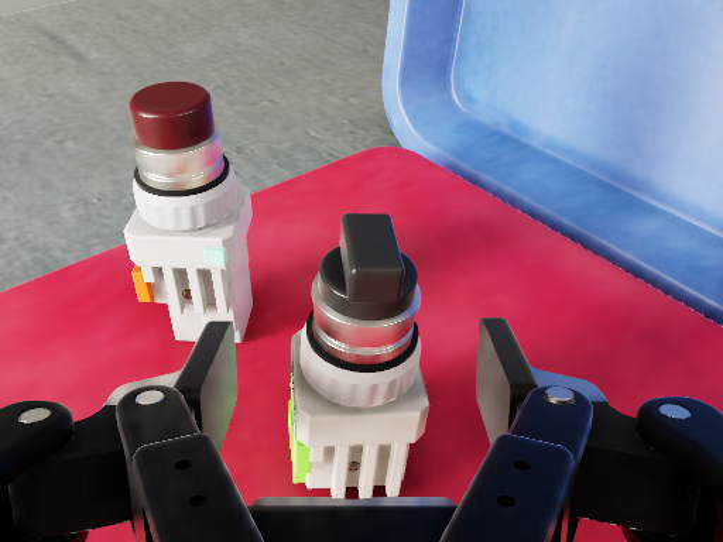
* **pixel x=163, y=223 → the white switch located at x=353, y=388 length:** 7.5 centimetres.
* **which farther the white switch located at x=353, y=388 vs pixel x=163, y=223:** Pixel x=163, y=223.
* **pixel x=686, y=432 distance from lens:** 11.6 centimetres.
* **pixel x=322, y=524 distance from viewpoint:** 10.0 centimetres.
